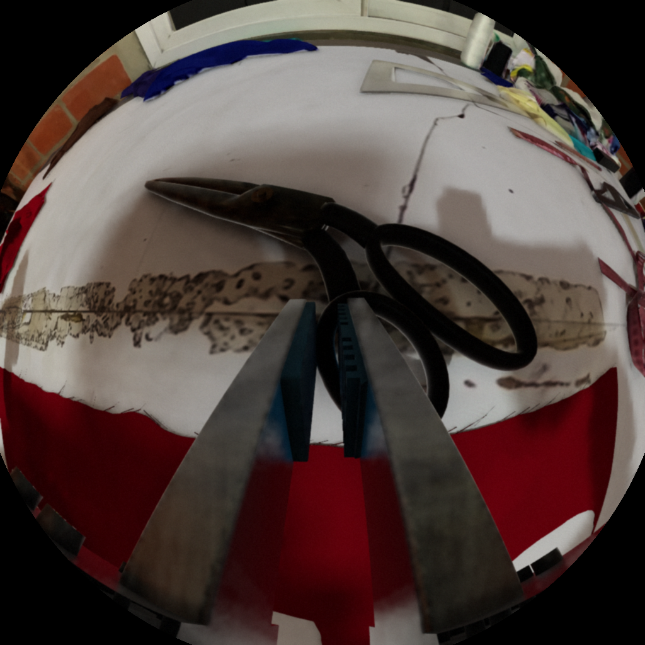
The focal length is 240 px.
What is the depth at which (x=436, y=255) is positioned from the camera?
90 mm

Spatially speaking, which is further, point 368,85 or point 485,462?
point 368,85

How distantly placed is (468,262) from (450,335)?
0.033 m

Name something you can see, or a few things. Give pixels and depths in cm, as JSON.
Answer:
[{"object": "dark metal scissors", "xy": [290, 217], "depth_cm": 9.6}, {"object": "set square", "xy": [382, 78], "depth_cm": 17.0}]

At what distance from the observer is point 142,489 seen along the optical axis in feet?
0.288

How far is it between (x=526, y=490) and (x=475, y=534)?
0.148m

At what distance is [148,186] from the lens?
0.131 m

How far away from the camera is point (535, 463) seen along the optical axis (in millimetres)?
80

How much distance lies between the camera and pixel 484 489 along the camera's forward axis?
8.1cm

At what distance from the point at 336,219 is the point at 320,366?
0.060 metres

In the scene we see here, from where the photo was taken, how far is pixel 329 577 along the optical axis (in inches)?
2.90

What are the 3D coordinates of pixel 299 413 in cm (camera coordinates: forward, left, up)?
(3.8, 0.4, -1.5)

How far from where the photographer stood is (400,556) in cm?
1.2

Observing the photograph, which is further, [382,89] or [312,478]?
[382,89]

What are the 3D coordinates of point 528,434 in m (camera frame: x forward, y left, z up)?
(0.086, -0.112, -0.061)

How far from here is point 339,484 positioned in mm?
88

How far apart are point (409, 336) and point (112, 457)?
7.16 inches
